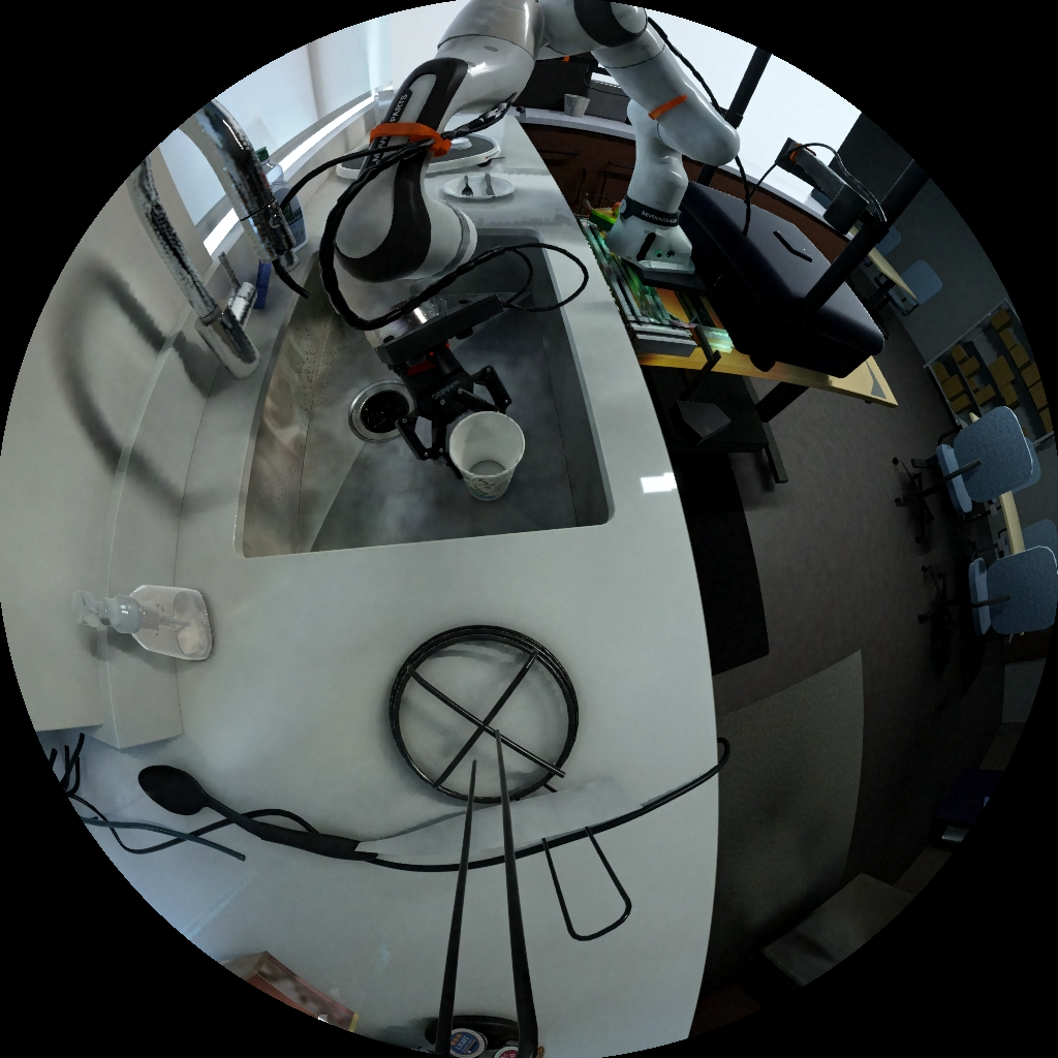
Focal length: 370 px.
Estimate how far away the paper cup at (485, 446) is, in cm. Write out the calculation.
Actual span ~ 10.2 cm
Endpoints: (467, 485), (502, 413)
Apparent span = sqrt((502 - 467)**2 + (485 - 413)**2) = 80 px
Distance from the camera = focal length * actual span / apparent span = 370 * 10.2 / 80 = 47.2 cm
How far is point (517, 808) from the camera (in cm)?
23.9
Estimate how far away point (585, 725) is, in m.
0.30
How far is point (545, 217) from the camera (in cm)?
52.2
